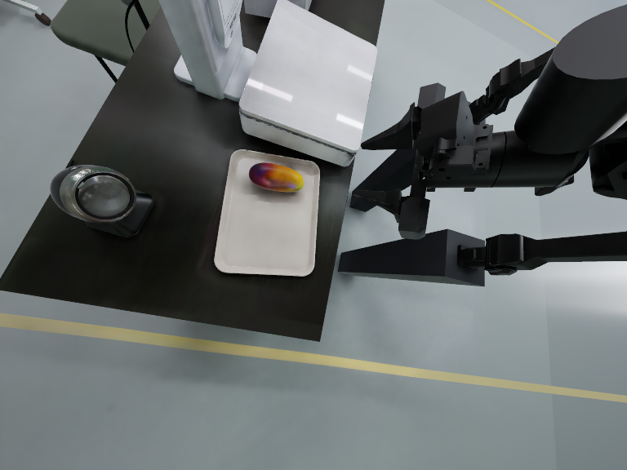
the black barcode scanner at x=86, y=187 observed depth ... 288 mm
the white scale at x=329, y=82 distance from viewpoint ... 475 mm
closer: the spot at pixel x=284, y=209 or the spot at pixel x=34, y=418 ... the spot at pixel x=284, y=209
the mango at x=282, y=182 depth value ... 441 mm
